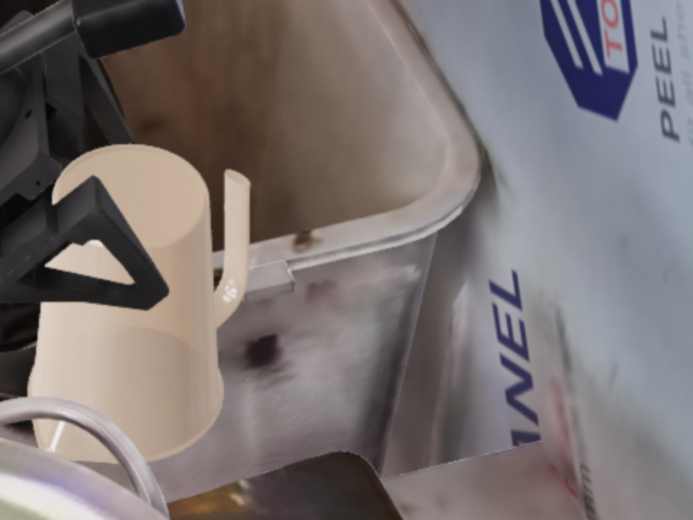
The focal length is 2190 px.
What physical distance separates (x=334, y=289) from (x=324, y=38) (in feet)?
0.87

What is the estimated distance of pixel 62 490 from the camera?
0.77m

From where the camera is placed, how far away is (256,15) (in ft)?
5.48

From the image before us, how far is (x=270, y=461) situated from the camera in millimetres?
1494

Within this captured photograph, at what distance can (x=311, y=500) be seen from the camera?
4.233 feet

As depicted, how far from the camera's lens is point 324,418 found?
147.9cm

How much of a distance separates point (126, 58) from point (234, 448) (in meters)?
0.37

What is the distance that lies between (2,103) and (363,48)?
2.106 feet

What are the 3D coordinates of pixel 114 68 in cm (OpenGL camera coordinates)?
(-17.8, 14.7, -168.4)

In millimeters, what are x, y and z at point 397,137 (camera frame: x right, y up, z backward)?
(35, 82, -1476)

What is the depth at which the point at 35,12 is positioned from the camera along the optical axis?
1.57 m

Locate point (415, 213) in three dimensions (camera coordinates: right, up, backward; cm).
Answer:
(4.2, 2.9, -134.4)

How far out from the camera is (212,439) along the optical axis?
1.45 m

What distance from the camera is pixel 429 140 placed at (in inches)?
56.15

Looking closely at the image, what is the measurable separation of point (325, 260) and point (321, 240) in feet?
0.04

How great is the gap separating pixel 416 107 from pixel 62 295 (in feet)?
1.82

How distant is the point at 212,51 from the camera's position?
170.4 cm
